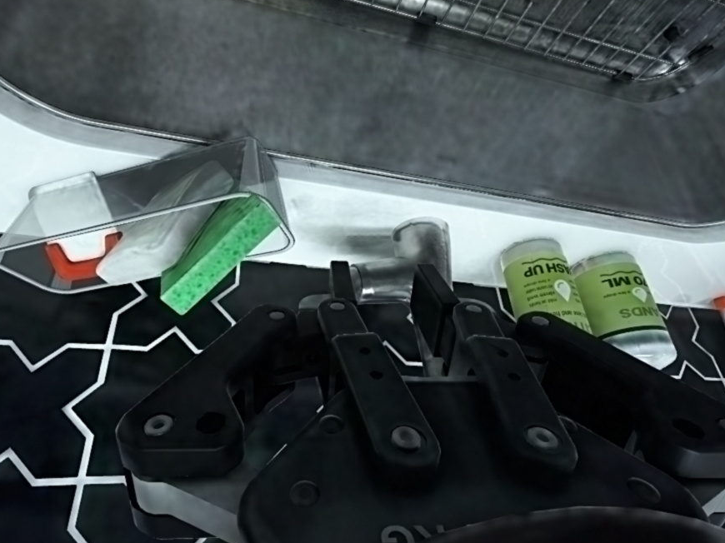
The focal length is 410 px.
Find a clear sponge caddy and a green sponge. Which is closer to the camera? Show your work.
Clear sponge caddy: at (212, 169), depth ≈ 27.6 cm
Green sponge: at (227, 227), depth ≈ 23.2 cm
Depths: 23.2 < 27.6
Closer: green sponge
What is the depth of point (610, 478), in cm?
7.7
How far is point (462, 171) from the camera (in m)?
0.389
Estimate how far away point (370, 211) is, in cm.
37.6
